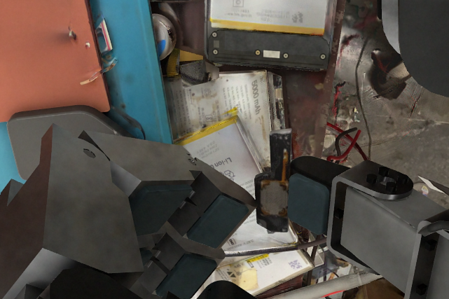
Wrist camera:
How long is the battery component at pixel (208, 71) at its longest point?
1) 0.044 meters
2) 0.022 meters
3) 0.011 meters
2
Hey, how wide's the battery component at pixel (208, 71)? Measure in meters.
0.014 meters
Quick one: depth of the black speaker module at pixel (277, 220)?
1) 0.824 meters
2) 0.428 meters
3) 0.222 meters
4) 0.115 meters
3
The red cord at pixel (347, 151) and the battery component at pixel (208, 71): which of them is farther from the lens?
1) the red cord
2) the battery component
1
